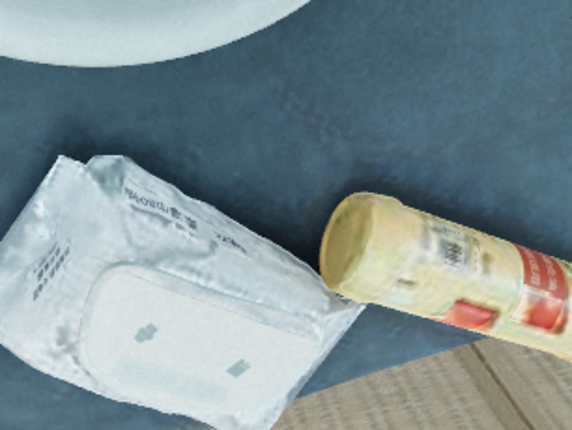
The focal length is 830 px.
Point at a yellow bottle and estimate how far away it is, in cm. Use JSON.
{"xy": [464, 270], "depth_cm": 44.5}
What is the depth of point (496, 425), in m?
1.250
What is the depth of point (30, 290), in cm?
40.7
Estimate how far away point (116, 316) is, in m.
0.390
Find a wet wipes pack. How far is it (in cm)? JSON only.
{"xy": [144, 298], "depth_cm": 38.8}
